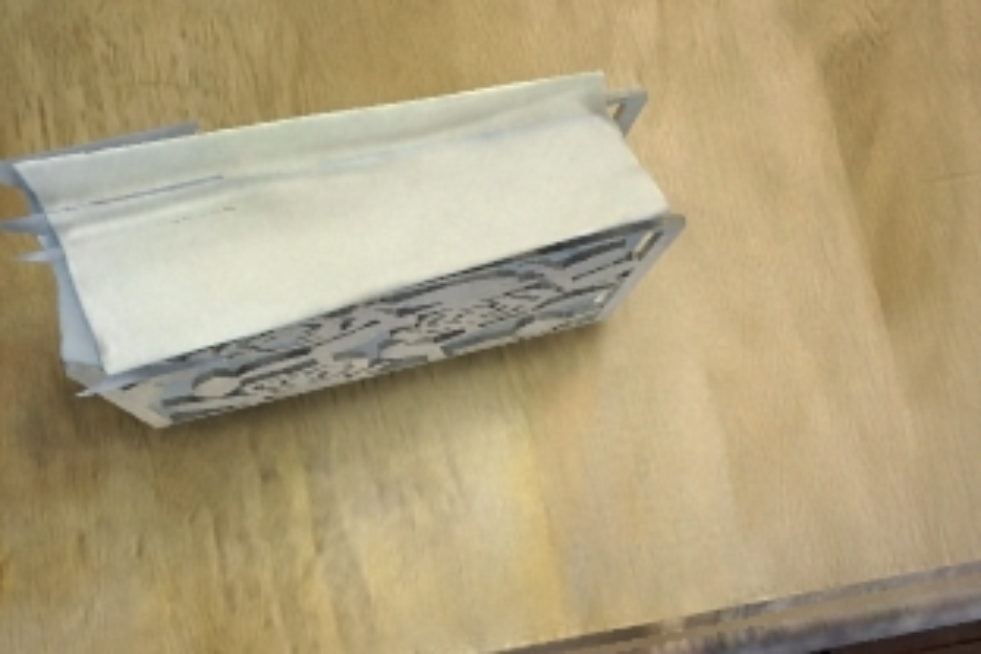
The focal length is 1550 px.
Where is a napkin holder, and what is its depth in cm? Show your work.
Position in the image: (303, 202)
Edge pixels: (60, 292), (643, 172)
Size in the image = sqrt((643 - 60)^2 + (292 - 172)^2) = 595 px
Actual size ≈ 14.1 cm
Depth = focal length * actual size / size in the image = 1550 * 14.1 / 595 = 36.7 cm
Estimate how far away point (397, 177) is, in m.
0.370
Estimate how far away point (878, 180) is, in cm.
54.6
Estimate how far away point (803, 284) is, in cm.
53.8
